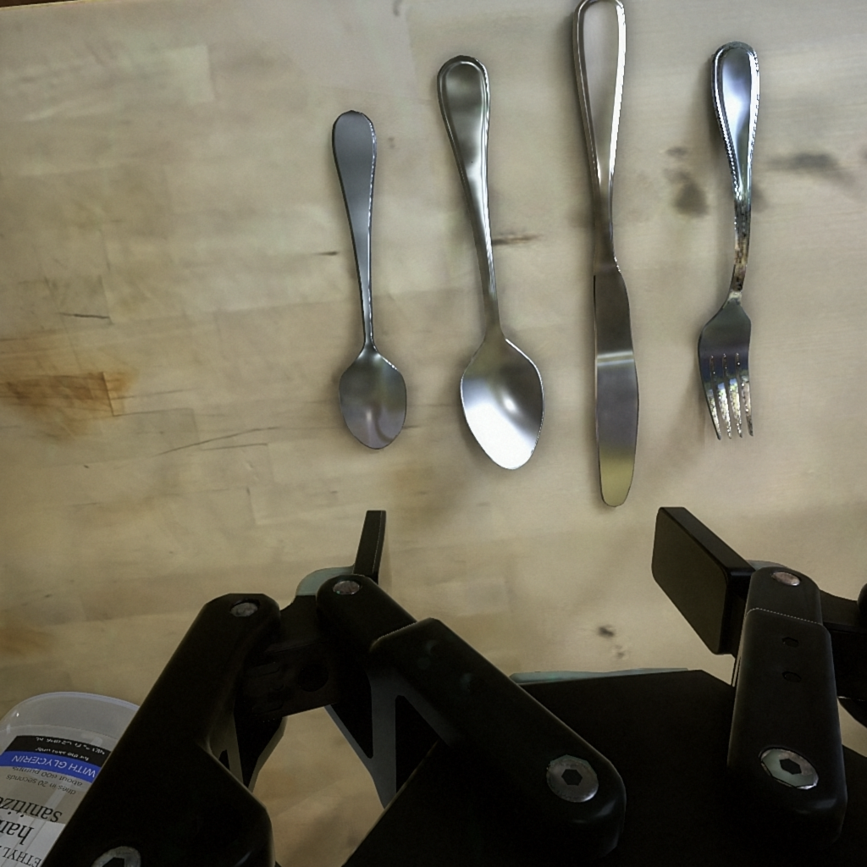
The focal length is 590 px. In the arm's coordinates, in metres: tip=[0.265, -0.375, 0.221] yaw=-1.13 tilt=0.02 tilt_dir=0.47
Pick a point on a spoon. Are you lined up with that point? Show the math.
Spoon: pixel (499, 369)
Where the gripper would land: (470, 414)
Offset right in the image ≈ 0.016 m
Offset up in the image ≈ 0.021 m
Image right, in the arm's axes = (cos(yaw), sin(yaw)) = (cos(-1.13), sin(-1.13)) = (0.427, -0.904)
Image up, in the arm's axes = (-sin(yaw), cos(yaw)) = (0.904, 0.427)
Move = offset right * image right + offset up * image up = 0.016 * (0.427, -0.904) + 0.021 * (0.904, 0.427) = (0.026, -0.005) m
Target = tip + move = (0.265, -0.375) + (0.026, -0.005) = (0.291, -0.380) m
Length of the move = sqrt(0.026^2 + (-0.005)^2) = 0.026 m
Lined up (within 0.02 m)? 0.026 >= 0.02, so no
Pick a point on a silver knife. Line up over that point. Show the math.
Silver knife: pixel (614, 434)
Where the gripper would land: (470, 414)
Offset right in the image ≈ 0.079 m
Offset up in the image ≈ -0.014 m
Image right, in the arm's axes = (cos(yaw), sin(yaw)) = (cos(-1.13), sin(-1.13)) = (0.427, -0.904)
Image up, in the arm's axes = (-sin(yaw), cos(yaw)) = (0.904, 0.427)
Move = offset right * image right + offset up * image up = 0.079 * (0.427, -0.904) + (-0.014) * (0.904, 0.427) = (0.021, -0.077) m
Target = tip + move = (0.265, -0.375) + (0.021, -0.077) = (0.286, -0.452) m
Length of the move = sqrt(0.021^2 + (-0.077)^2) = 0.080 m
Lined up before moving (within 0.02 m)? 0.080 >= 0.02, so no
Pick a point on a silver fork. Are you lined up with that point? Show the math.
Silver fork: pixel (731, 91)
Where the gripper would land: (470, 414)
Offset right in the image ≈ 0.118 m
Offset up in the image ≈ 0.150 m
Image right, in the arm's axes = (cos(yaw), sin(yaw)) = (cos(-1.13), sin(-1.13)) = (0.427, -0.904)
Image up, in the arm's axes = (-sin(yaw), cos(yaw)) = (0.904, 0.427)
Move = offset right * image right + offset up * image up = 0.118 * (0.427, -0.904) + 0.150 * (0.904, 0.427) = (0.186, -0.043) m
Target = tip + move = (0.265, -0.375) + (0.186, -0.043) = (0.451, -0.418) m
Length of the move = sqrt(0.186^2 + (-0.043)^2) = 0.191 m
Lined up (within 0.02 m)? 0.191 >= 0.02, so no
